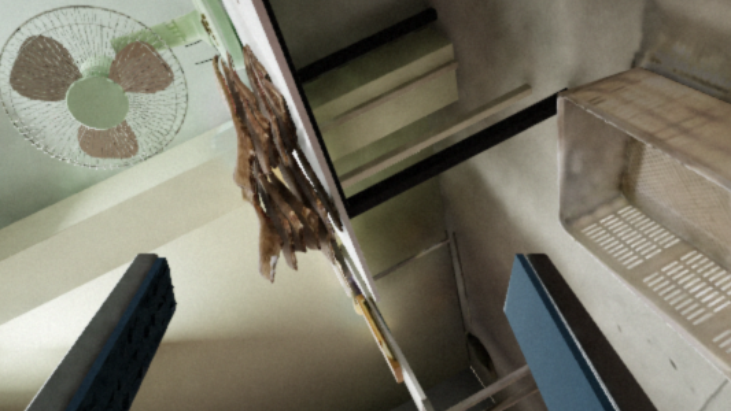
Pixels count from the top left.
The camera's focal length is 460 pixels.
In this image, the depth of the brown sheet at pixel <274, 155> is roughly 75.8 cm.
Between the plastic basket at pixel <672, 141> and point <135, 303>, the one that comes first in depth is point <135, 303>.
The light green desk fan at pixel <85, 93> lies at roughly 107.8 cm from the camera.
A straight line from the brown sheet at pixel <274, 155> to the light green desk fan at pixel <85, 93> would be 64.4 cm long.
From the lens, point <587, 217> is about 123.3 cm away.
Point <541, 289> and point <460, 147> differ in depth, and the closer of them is point <541, 289>.
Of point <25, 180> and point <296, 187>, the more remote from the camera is point <25, 180>.
